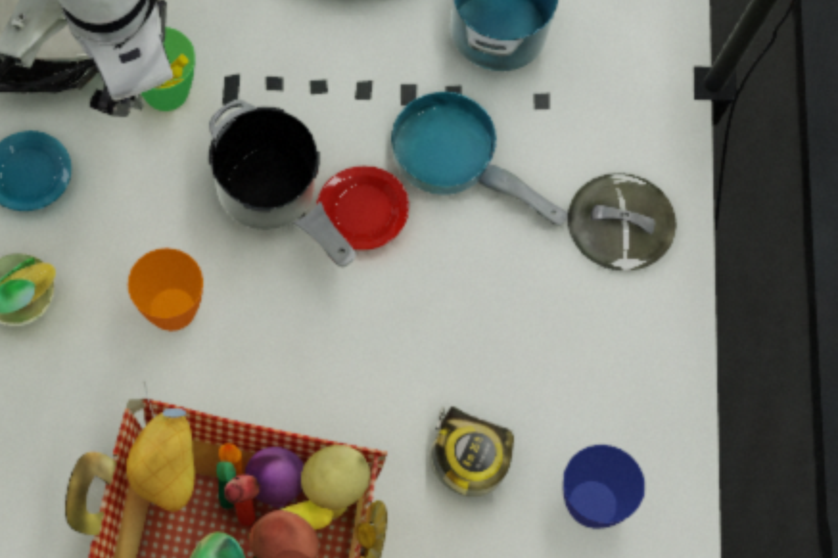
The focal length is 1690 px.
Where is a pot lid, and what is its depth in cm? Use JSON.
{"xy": [631, 219], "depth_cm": 179.0}
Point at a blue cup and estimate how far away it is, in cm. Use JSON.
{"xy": [587, 484], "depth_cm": 170.0}
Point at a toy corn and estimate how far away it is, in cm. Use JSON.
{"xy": [18, 294], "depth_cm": 177.0}
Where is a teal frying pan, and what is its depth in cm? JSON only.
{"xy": [430, 158], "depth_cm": 185.3}
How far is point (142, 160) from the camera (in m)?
1.88
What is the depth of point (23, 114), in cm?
191.0
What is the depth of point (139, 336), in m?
1.80
